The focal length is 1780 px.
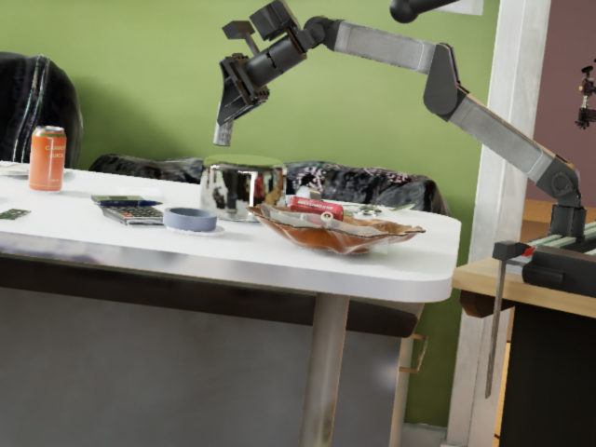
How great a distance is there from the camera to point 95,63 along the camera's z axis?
4.308m

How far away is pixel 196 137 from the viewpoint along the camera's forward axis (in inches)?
169.10

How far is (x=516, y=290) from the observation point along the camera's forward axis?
295.0 cm

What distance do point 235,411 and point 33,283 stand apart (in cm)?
51.1

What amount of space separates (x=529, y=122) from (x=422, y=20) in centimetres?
35.3

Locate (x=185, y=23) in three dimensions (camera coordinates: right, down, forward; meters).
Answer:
(-0.268, -0.478, 4.263)

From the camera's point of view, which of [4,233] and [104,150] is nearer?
[4,233]

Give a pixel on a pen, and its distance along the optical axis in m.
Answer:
(146, 204), 3.261 m

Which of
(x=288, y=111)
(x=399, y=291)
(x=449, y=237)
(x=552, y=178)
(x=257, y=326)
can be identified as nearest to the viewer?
(x=399, y=291)

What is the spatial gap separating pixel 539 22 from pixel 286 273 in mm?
1366

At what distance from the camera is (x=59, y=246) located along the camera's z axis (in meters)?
2.983

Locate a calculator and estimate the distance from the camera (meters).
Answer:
(124,215), 3.169 meters

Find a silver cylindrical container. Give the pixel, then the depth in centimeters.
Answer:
(225, 130), 332.3 centimeters

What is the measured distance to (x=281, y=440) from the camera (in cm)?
384.4

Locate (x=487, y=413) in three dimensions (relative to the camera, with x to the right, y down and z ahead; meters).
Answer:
(0.449, 0.449, 4.219)

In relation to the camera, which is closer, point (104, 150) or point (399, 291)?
point (399, 291)

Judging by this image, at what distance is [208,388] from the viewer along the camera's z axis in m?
3.844

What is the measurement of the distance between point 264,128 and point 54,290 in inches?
29.00

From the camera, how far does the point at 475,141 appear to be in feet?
13.774

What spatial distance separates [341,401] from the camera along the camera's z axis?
12.520ft

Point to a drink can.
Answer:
(43, 155)
